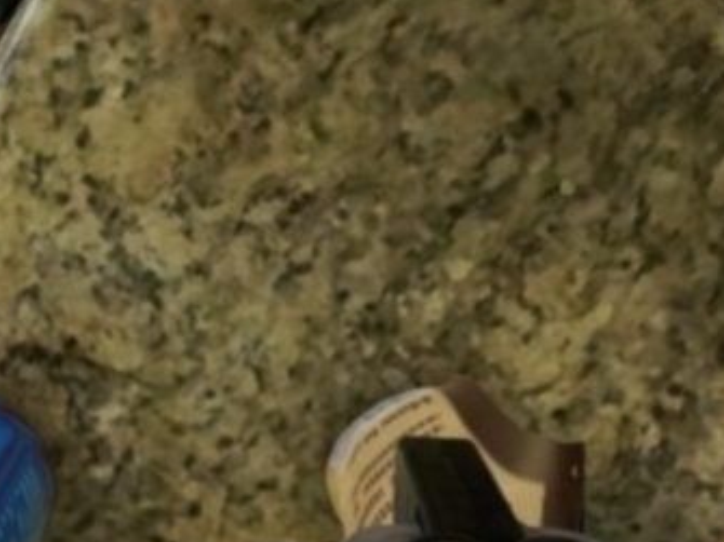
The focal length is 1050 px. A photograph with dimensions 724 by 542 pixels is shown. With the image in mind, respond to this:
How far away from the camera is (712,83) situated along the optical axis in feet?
1.14

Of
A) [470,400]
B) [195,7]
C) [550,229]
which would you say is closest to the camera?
[470,400]

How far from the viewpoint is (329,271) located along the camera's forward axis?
0.35 meters

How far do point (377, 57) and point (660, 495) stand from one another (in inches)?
7.14

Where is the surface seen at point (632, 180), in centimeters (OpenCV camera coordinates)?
(8.7, -3.0, 35.3)

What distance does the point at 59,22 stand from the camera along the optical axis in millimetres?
324

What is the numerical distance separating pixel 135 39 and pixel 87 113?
2.8 cm

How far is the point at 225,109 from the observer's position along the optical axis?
0.34m

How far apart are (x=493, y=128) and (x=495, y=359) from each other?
78 millimetres

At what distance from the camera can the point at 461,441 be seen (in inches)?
6.52

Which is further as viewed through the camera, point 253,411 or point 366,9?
point 253,411

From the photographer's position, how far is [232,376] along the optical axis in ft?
1.17

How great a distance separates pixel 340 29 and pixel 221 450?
0.485 ft

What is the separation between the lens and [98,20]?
325mm

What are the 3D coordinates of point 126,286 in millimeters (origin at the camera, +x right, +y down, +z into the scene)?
(-79, 5, 345)

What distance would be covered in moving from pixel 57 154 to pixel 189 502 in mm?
129

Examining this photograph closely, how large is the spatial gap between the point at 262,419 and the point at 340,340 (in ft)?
0.13

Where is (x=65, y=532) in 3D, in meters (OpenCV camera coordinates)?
(-0.104, 0.092, 0.363)

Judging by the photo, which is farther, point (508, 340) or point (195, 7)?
point (508, 340)

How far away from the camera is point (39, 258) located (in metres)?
0.34

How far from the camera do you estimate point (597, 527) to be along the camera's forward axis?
14.94 inches

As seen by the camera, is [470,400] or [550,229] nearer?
[470,400]

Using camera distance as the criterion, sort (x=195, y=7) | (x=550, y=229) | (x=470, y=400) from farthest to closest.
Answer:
(x=550, y=229)
(x=195, y=7)
(x=470, y=400)
